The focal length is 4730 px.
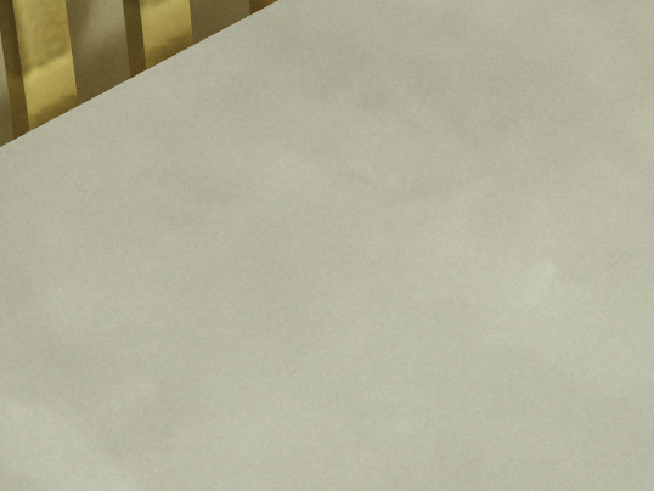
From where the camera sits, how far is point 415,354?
1527mm

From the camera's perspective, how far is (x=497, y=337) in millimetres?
1537

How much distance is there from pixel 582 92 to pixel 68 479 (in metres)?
0.267

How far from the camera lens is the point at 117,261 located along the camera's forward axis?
154.5 cm

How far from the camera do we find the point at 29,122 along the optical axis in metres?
1.658

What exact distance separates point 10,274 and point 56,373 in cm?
4.8

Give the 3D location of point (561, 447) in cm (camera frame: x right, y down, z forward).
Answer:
(7.4, 6.4, 150.1)

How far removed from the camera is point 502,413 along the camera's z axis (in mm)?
1510

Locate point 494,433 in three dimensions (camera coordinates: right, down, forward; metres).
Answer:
(0.053, 0.060, 1.503)

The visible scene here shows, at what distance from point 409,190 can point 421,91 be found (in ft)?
0.171

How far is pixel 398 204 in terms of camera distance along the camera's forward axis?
1580 millimetres

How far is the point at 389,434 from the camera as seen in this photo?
4.915 feet

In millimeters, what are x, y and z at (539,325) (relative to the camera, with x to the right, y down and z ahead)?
(69, 26, 1543)

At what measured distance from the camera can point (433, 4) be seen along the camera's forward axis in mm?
1662

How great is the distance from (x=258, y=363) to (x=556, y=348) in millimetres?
99

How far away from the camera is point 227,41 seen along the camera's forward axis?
1635 millimetres
